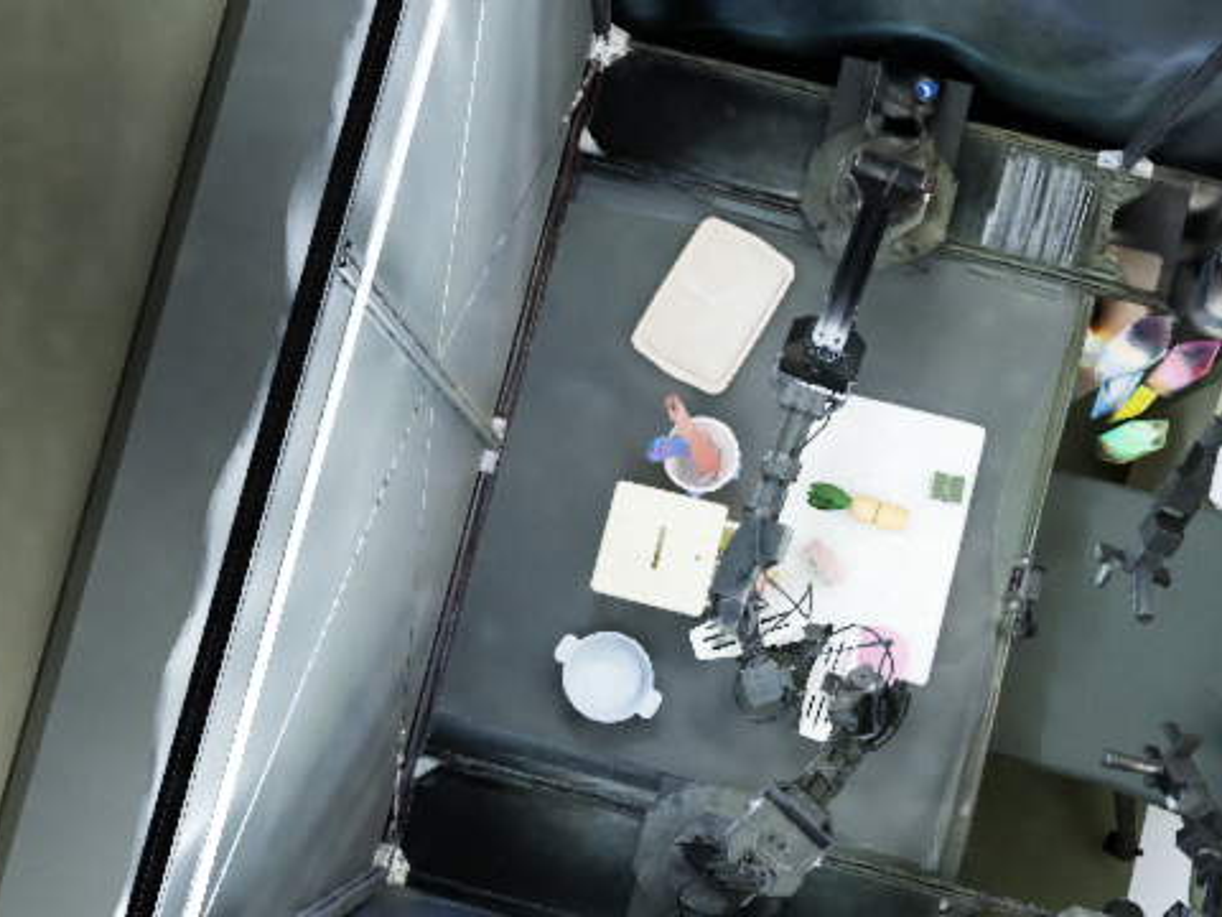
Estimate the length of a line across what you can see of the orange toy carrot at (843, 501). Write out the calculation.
Actual span ~ 9.5 cm
Opposite edges: (809, 491), (875, 512)
Span in the image = sqrt((875 - 809)**2 + (512 - 491)**2) = 69 px
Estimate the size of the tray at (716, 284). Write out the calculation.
Actual span ~ 22.7 cm
Opposite edges: (670, 373), (755, 237)
Span in the image = sqrt((755 - 670)**2 + (373 - 237)**2) = 160 px
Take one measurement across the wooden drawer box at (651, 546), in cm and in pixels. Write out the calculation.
Actual span ~ 15.2 cm
Opposite edges: (603, 534), (714, 562)
Span in the image = sqrt((714 - 603)**2 + (562 - 534)**2) = 114 px
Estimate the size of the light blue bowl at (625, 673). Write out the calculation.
Actual span ~ 12.1 cm
Opposite edges: (604, 631), (612, 720)
Span in the image = sqrt((612 - 604)**2 + (720 - 631)**2) = 89 px
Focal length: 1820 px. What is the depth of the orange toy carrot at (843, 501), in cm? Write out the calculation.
Distance = focal length * actual span / span in the image = 1820 * 9.5 / 69 = 250.6 cm
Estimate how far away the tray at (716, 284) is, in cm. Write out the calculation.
Distance = focal length * actual span / span in the image = 1820 * 22.7 / 160 = 258.2 cm
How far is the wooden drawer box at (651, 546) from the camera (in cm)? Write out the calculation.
Distance = focal length * actual span / span in the image = 1820 * 15.2 / 114 = 242.7 cm
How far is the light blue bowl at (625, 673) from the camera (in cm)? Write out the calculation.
Distance = focal length * actual span / span in the image = 1820 * 12.1 / 89 = 247.4 cm
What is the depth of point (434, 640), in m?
2.535
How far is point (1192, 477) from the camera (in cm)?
222.4
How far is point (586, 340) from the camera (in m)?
2.566
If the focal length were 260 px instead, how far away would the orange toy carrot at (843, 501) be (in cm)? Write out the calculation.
Distance = focal length * actual span / span in the image = 260 * 9.5 / 69 = 35.8 cm
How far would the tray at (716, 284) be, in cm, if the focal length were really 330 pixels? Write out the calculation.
Distance = focal length * actual span / span in the image = 330 * 22.7 / 160 = 46.8 cm
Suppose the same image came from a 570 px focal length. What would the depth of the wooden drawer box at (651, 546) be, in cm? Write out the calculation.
Distance = focal length * actual span / span in the image = 570 * 15.2 / 114 = 76.0 cm
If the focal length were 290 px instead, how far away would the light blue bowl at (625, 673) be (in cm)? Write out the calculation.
Distance = focal length * actual span / span in the image = 290 * 12.1 / 89 = 39.4 cm
